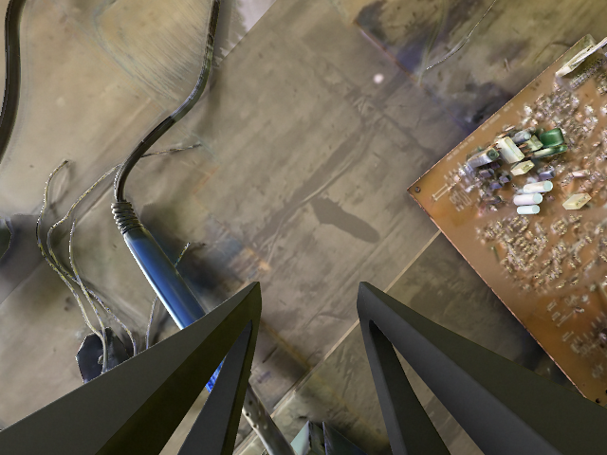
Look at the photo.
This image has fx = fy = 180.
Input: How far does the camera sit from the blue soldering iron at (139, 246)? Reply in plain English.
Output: The blue soldering iron at (139, 246) lies at roughly 11.4 cm from the camera.
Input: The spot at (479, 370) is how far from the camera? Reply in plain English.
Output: The spot at (479, 370) has a depth from the camera of 2.9 cm.
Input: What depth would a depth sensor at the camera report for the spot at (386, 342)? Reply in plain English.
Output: The spot at (386, 342) has a depth from the camera of 6.3 cm.
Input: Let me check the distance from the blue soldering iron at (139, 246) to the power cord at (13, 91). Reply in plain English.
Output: The real-world distance between the blue soldering iron at (139, 246) and the power cord at (13, 91) is approximately 12.1 cm.
